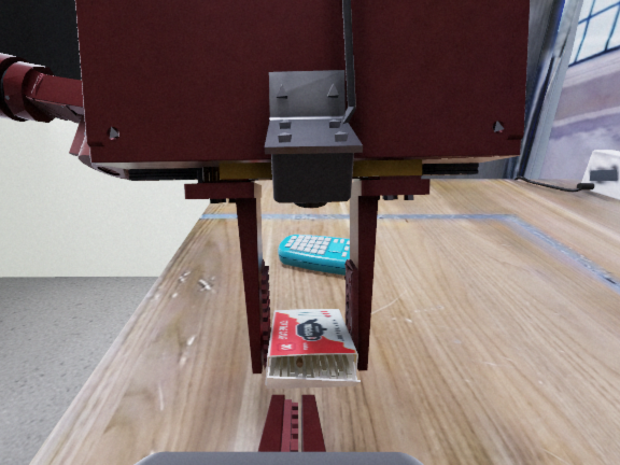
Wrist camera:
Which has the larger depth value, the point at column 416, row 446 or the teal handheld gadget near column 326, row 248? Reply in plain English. The teal handheld gadget near column 326, row 248 is more distant.
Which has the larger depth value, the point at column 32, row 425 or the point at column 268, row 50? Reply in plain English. The point at column 32, row 425 is more distant.
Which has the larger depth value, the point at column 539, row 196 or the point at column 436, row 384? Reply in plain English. The point at column 539, row 196 is more distant.
